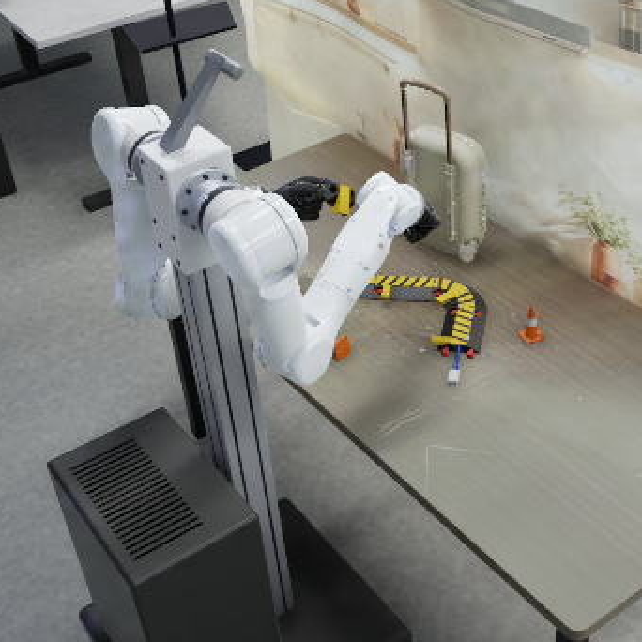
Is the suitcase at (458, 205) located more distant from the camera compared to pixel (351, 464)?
no
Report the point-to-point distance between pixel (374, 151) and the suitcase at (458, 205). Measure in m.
Looks like 0.61m.
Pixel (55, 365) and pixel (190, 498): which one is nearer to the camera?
Pixel (190, 498) is the nearer one.
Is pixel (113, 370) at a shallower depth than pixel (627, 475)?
no
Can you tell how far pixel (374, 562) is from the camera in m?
It's roughly 2.71m from the lens.
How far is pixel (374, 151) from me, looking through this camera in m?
Roughly 2.89m.
